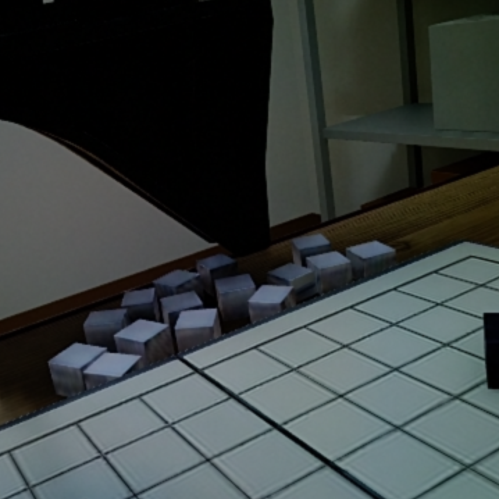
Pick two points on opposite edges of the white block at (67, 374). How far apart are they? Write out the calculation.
True span ≈ 1.5 cm
Edge pixels: (58, 394), (84, 344)
Span in the image = √((84 - 58)² + (394 - 344)²) = 56 px
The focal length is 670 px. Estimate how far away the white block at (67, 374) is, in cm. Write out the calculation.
Distance from the camera = focal length · true span / span in the image = 670 · 1.5 / 56 = 17.9 cm
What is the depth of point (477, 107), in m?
1.456
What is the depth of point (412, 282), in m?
0.168
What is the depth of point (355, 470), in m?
0.106
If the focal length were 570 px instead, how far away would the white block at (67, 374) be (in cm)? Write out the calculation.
Distance from the camera = focal length · true span / span in the image = 570 · 1.5 / 56 = 15.3 cm
